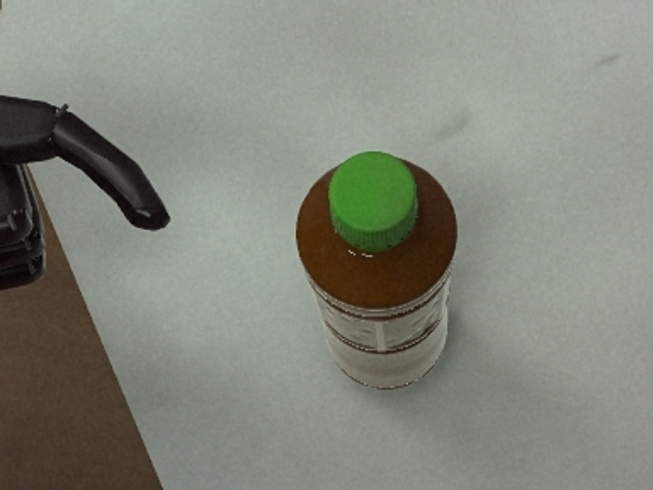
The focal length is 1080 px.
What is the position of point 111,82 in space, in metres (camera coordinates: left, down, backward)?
(0.125, -0.094, -0.630)

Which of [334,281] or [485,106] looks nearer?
[334,281]

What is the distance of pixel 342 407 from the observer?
56.1 cm

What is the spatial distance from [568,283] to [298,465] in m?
0.171

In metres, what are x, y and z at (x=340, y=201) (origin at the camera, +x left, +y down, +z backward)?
(-0.005, -0.015, -0.369)

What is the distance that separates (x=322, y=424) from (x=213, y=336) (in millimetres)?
75

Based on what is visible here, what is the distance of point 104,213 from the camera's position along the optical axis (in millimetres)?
604

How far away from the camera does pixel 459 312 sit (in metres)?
0.571

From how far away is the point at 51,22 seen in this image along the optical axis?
64.5 centimetres

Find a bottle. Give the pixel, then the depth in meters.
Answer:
(402, 293), 0.397 meters

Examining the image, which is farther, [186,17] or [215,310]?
[186,17]

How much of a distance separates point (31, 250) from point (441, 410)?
23.5 centimetres

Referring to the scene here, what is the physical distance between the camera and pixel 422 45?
2.041 ft

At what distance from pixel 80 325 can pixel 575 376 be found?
915 millimetres

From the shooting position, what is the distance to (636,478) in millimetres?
538

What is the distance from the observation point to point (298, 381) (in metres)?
0.566

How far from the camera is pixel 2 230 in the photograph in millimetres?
398

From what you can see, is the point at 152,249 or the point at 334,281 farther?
the point at 152,249
